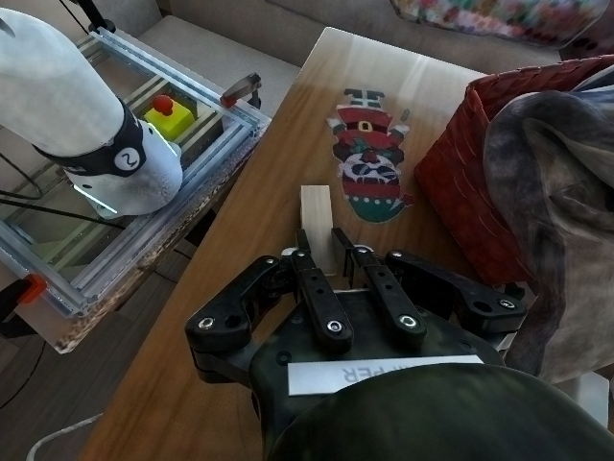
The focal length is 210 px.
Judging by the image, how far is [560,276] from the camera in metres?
0.111

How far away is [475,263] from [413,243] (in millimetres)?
50

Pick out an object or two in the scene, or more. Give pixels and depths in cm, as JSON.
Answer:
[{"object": "white cable", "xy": [42, 441], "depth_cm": 15.1}]

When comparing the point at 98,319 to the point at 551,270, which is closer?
the point at 551,270

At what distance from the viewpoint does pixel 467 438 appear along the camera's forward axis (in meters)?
0.031

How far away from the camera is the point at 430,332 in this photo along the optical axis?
80 millimetres

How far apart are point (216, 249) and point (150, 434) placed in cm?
12.6

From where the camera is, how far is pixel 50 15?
545mm

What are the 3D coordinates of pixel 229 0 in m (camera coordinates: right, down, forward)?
(-0.399, -1.147, 1.039)

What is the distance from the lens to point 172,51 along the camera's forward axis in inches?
39.78

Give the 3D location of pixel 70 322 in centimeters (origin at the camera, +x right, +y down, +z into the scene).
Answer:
(-40.1, 15.4, 32.7)

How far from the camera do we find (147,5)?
104.5 cm

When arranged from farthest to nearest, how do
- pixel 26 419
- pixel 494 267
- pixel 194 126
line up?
pixel 26 419 > pixel 194 126 > pixel 494 267

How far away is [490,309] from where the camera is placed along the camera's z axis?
0.296 feet

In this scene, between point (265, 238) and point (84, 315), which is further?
point (84, 315)

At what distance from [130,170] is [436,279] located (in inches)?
15.06

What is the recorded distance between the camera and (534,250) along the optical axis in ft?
0.397

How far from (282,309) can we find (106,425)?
0.133 metres
